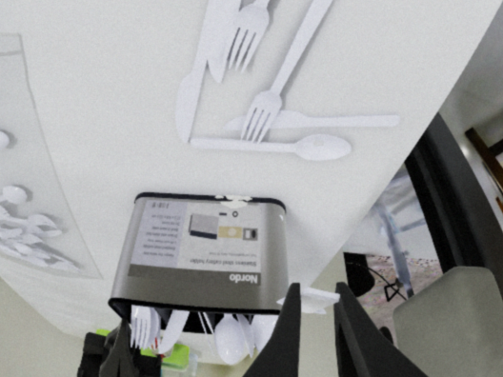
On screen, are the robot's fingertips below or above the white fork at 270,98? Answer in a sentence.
In the photo, the robot's fingertips are below the white fork at 270,98.
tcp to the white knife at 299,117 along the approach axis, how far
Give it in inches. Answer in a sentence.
Measured along the approach axis, the fingertips are short of the white knife at 299,117 by 7.3 in.
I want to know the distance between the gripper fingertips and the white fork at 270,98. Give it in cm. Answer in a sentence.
The Euclidean distance from the gripper fingertips to the white fork at 270,98 is 17.9 cm.
